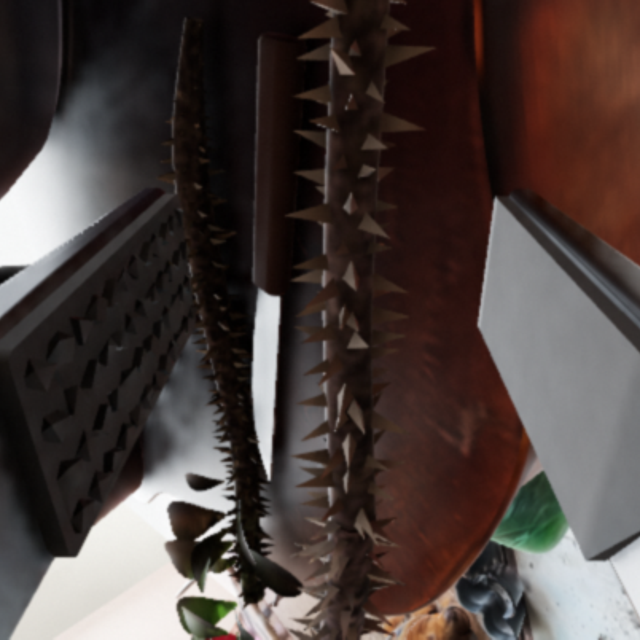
lateral delta fingertips to the knife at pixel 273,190
Use a full sentence.

Measured sideways from the fingers, the position of the knife is 0.025 meters left.

Tell me the along-axis distance from the gripper's tips to the thorny branch at pixel 215,327. Use a full sentence.

Looking down the gripper's axis, the fingertips are behind the thorny branch at pixel 215,327 by 0.135 meters.

Work out where to send the fingers, relative to themselves, to reach the point at 265,381. Use a full sentence.

Getting the fingertips onto the point at 265,381 requires moving 0.036 meters left, 0.113 meters down and 0.123 meters forward.

